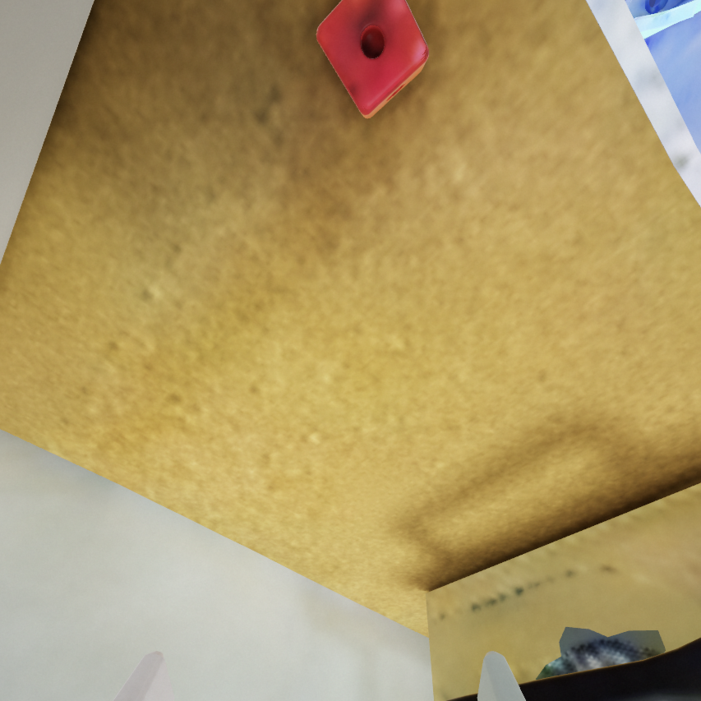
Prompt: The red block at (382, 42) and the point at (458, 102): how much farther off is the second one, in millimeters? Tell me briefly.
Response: Around 31 millimeters, I think.

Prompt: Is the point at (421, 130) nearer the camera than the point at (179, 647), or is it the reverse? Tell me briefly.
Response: The point at (421, 130) is nearer.

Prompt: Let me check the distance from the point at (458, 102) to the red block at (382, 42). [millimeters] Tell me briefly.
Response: Roughly 51 millimeters.

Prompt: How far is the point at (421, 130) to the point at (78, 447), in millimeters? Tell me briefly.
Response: It comes to 371 millimeters.

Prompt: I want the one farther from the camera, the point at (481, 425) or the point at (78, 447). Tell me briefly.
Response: It's the point at (78, 447).

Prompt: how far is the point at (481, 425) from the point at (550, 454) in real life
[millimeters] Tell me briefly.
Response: Looks like 69 millimeters.

